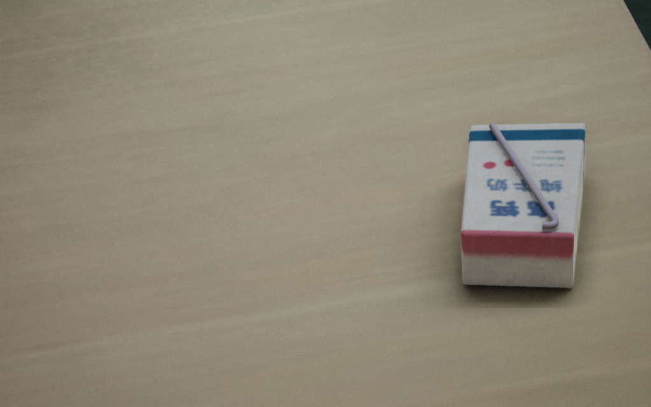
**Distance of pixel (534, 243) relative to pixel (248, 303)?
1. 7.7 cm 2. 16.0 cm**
2

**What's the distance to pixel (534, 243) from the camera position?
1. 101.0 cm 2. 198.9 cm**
1

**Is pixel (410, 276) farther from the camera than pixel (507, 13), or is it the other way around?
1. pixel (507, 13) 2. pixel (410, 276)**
1

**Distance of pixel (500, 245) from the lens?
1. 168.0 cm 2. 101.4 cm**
2

